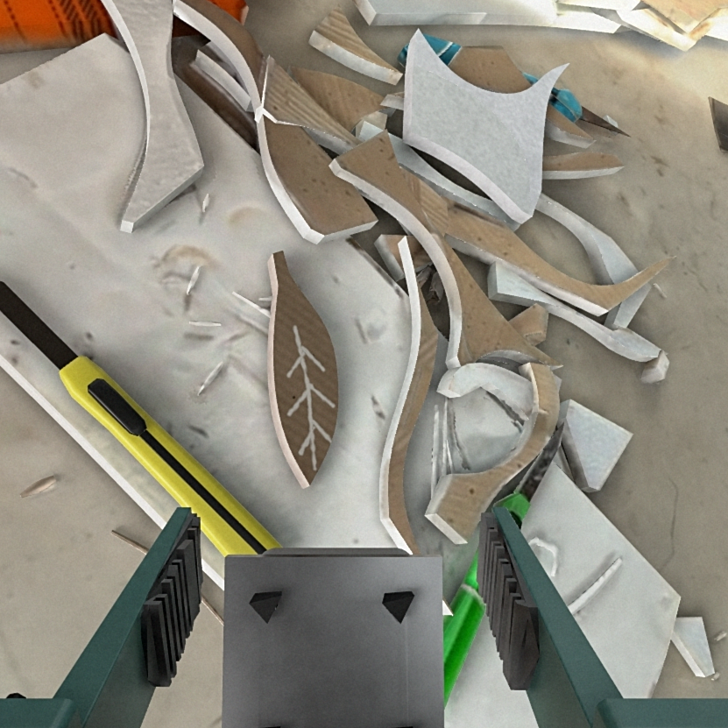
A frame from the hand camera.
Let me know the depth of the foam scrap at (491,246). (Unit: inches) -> 15.0
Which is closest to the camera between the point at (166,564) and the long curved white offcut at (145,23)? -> point at (166,564)
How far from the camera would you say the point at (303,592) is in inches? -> 2.9
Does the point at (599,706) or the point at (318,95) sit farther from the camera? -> point at (318,95)
